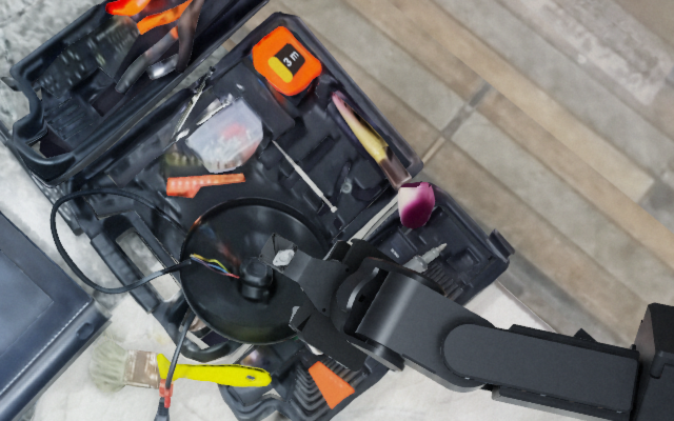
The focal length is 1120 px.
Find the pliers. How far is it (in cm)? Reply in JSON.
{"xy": [173, 63], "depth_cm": 119.5}
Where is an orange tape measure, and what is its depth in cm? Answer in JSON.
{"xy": [293, 78], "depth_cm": 121.1}
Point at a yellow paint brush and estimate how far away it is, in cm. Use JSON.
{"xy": [111, 367], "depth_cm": 116.7}
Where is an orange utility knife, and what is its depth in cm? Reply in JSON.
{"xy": [184, 184], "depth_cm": 118.5}
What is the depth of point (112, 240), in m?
1.164
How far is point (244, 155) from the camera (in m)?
1.200
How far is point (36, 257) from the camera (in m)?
1.143
